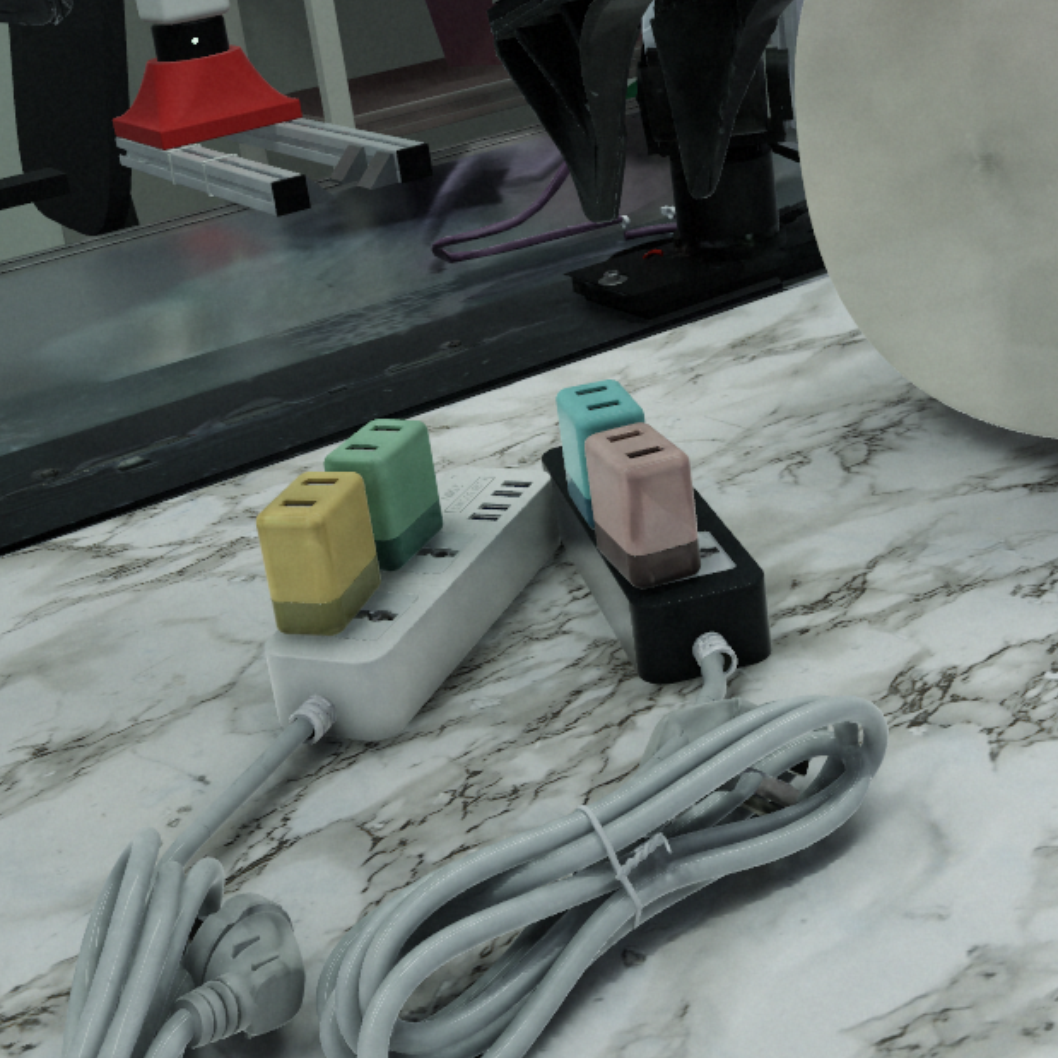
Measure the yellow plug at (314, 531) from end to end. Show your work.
True span: about 6.1 cm
Opposite edges: (304, 471), (333, 635)
Span in the image = sqrt((333 - 304)^2 + (635 - 471)^2) = 167 px
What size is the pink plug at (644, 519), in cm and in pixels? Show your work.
True span: about 5.9 cm
Opposite edges: (633, 424), (653, 586)
Span in the image = sqrt((653 - 633)^2 + (586 - 424)^2) = 163 px
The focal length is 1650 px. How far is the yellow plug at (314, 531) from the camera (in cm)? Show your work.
Depth = focal length * true span / span in the image = 1650 * 6.1 / 167 = 60.3 cm
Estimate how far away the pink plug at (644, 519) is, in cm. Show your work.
Depth = focal length * true span / span in the image = 1650 * 5.9 / 163 = 59.7 cm
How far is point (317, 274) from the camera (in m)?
1.16
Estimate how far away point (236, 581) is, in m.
0.70
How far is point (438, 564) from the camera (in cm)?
61.4
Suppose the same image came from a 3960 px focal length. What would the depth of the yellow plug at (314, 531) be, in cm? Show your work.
Depth = focal length * true span / span in the image = 3960 * 6.1 / 167 = 144.6 cm
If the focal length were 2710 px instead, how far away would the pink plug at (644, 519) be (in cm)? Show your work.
Depth = focal length * true span / span in the image = 2710 * 5.9 / 163 = 98.1 cm
